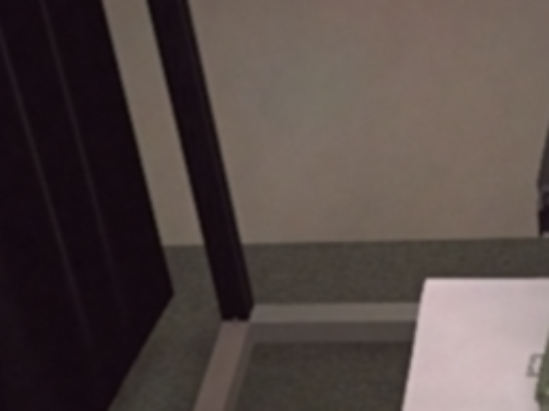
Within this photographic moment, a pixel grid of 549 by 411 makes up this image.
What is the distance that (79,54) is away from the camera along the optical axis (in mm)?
2474

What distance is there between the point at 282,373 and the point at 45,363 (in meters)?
0.58

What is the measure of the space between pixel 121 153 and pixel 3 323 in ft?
1.74

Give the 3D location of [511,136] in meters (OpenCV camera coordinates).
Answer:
(0.597, -0.173, 3.415)

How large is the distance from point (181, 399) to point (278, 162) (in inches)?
35.81

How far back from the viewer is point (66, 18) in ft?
7.98

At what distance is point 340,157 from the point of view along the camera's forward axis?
346.9 cm

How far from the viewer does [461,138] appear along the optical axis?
11.313 feet

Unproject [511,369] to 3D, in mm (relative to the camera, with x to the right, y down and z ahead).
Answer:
(294, 203, 1684)

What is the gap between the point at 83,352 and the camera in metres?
2.49

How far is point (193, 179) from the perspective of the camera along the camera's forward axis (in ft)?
8.79

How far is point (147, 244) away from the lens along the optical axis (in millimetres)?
2744

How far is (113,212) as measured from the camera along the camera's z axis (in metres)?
2.63

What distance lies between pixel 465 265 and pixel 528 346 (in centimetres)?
127.4

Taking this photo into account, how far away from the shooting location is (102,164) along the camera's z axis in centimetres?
258.0

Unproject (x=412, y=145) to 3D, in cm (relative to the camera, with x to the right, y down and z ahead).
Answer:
(35.0, -15.3, 346.2)
